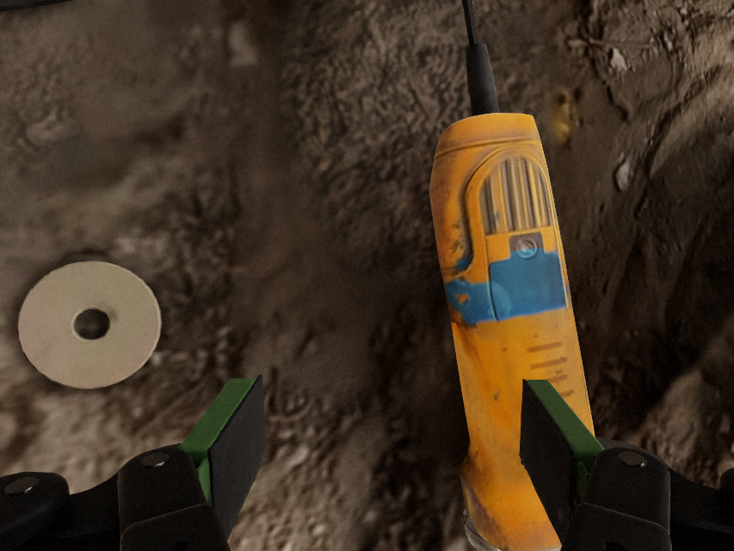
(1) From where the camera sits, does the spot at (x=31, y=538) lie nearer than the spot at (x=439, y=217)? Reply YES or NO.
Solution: YES
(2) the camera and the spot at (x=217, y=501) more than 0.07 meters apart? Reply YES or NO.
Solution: YES
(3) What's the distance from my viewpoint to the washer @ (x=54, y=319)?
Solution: 0.242 meters
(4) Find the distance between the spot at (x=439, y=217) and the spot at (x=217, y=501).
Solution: 0.182 meters
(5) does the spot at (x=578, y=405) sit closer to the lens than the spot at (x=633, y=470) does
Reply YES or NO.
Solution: NO
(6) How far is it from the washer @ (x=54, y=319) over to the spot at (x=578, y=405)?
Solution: 0.253 meters
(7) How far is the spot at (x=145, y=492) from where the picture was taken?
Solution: 0.078 meters
